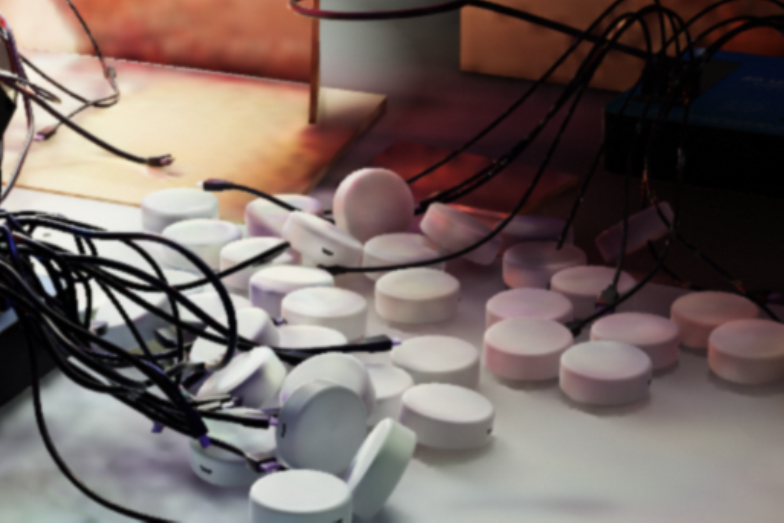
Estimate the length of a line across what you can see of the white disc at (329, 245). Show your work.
True span ≈ 4.9 cm
Opposite edges: (285, 223), (358, 259)
Apparent span = √((358 − 285)² + (259 − 223)²) = 81 px
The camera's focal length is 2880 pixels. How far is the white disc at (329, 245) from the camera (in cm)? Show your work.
Depth = focal length × true span / apparent span = 2880 × 4.9 / 81 = 174.2 cm
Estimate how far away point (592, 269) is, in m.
1.68
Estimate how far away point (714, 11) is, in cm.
203.0
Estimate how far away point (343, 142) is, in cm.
196.0
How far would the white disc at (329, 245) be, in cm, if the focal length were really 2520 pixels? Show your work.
Depth = focal length × true span / apparent span = 2520 × 4.9 / 81 = 152.4 cm
